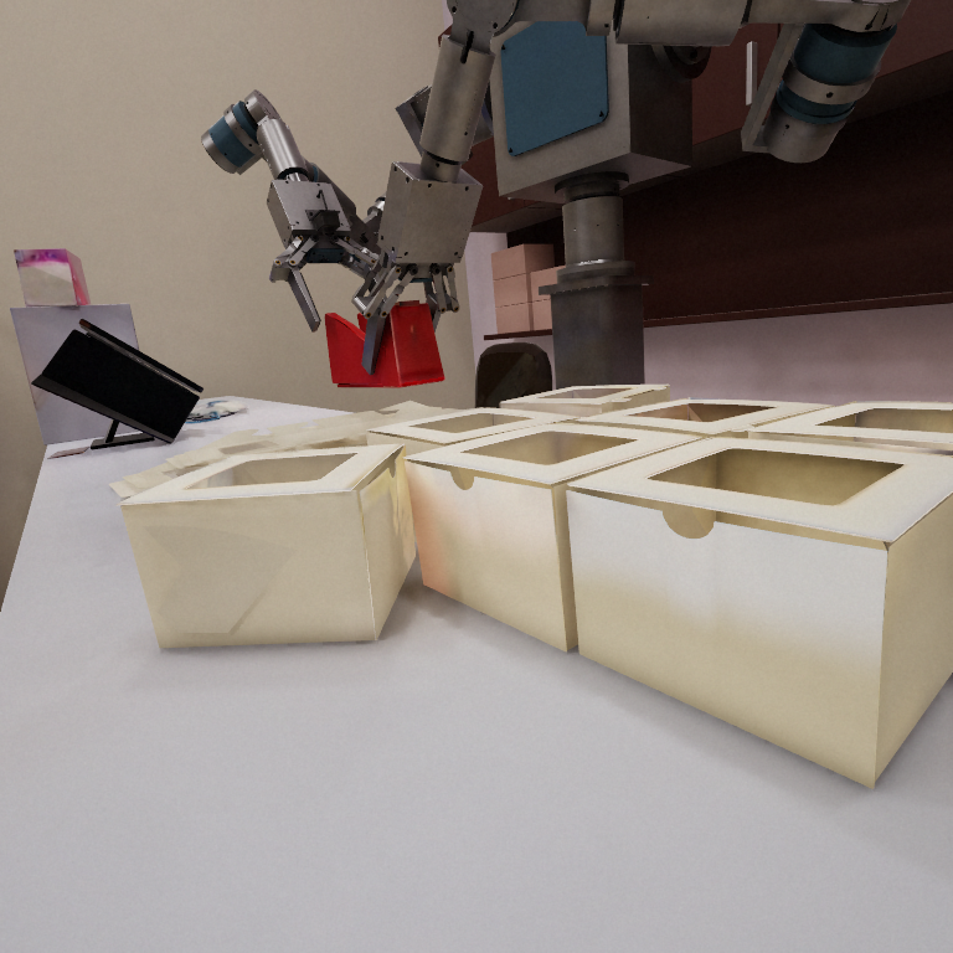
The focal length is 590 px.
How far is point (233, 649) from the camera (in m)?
0.335
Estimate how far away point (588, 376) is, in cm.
102.6
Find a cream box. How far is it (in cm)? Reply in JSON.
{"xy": [777, 539], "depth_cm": 19.8}
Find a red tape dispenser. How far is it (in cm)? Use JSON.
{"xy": [415, 351], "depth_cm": 65.9}
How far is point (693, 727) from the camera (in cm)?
23.6
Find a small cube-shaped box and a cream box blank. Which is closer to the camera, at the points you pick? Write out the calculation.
Small cube-shaped box: at (68, 288), depth: about 138.6 cm
Cream box blank: at (359, 426), depth: about 104.2 cm
Depths: 104.2 < 138.6
Answer: cream box blank
